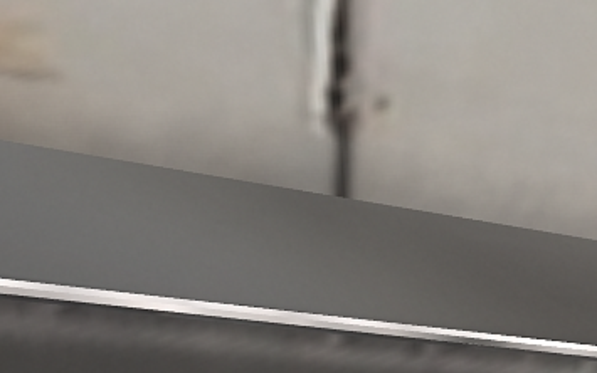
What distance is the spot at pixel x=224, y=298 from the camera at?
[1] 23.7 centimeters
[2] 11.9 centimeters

2

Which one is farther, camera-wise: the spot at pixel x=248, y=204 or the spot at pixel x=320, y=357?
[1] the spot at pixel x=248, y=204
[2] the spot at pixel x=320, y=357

1

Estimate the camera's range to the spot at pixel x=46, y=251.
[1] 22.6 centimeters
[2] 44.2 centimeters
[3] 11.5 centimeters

3

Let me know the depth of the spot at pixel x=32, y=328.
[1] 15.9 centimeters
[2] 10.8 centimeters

2

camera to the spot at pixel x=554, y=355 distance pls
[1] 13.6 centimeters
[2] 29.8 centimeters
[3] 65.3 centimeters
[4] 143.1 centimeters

1

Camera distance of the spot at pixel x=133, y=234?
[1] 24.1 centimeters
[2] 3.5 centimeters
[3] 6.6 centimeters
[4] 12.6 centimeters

4

